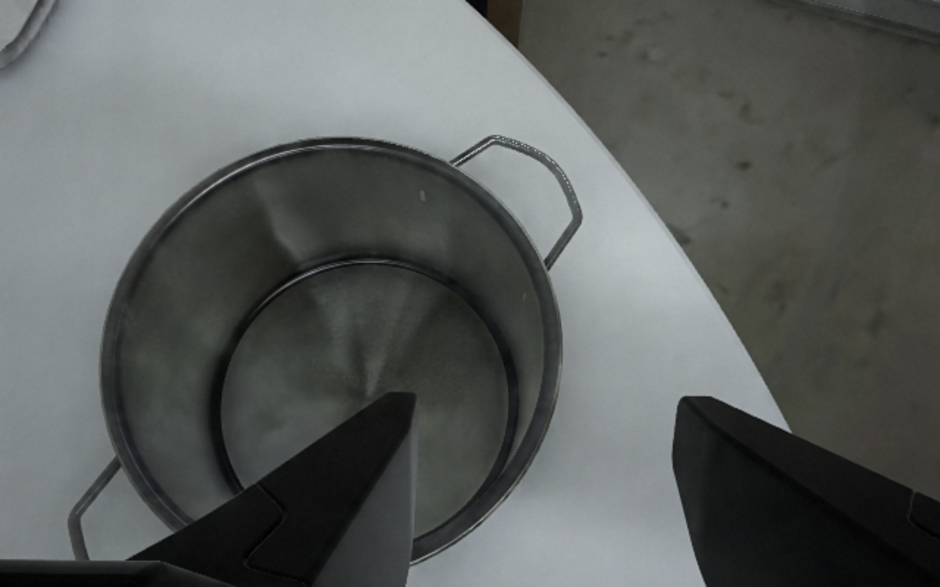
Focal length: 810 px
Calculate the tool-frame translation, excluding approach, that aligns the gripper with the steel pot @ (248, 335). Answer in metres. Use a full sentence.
The in-plane displacement from the gripper axis to the steel pot @ (248, 335) amounts to 0.074 m to the left and 0.035 m down.
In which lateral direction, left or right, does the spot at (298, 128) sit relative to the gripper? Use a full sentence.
With the gripper as reference, the spot at (298, 128) sits to the left.
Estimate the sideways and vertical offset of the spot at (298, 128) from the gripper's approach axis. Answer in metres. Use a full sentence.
To line the gripper up with the spot at (298, 128) in its own frame, it should move 0.064 m to the left and 0.019 m up.
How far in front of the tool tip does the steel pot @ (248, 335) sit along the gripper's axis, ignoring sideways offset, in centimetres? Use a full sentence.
In the gripper's forward direction, the gap from the tips to the steel pot @ (248, 335) measures 12.4 cm.
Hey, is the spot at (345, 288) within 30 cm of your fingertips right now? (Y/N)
Y.
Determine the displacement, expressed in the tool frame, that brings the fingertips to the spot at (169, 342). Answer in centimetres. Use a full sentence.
The hand-frame displacement from the fingertips to the spot at (169, 342) is 8.2 cm to the left, 2.2 cm down and 8.5 cm forward.
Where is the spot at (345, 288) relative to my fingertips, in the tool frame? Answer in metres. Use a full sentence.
In the end effector's own frame, reaching the spot at (345, 288) takes a move of 0.046 m to the left, 0.024 m down and 0.133 m forward.
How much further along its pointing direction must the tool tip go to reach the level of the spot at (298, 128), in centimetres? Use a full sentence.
For the fingertips to be even with the spot at (298, 128), the arm must advance 16.6 cm.
